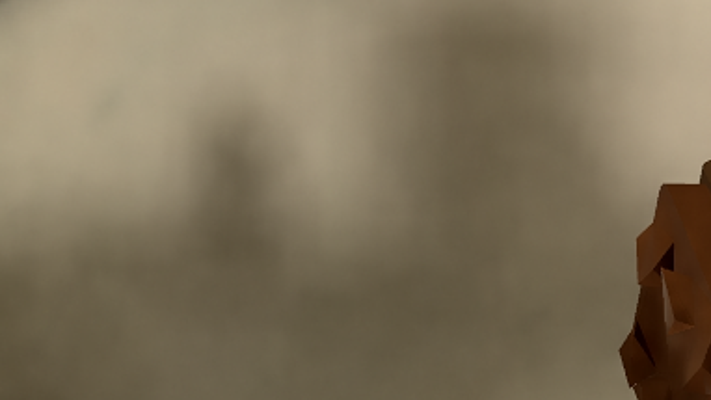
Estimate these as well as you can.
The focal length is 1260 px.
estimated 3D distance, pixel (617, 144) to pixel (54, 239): 7.9 centimeters
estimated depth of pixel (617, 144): 17.3 centimeters
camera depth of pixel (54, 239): 17.6 centimeters
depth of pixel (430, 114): 17.4 centimeters
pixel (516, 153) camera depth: 17.4 centimeters
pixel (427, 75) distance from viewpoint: 17.3 centimeters
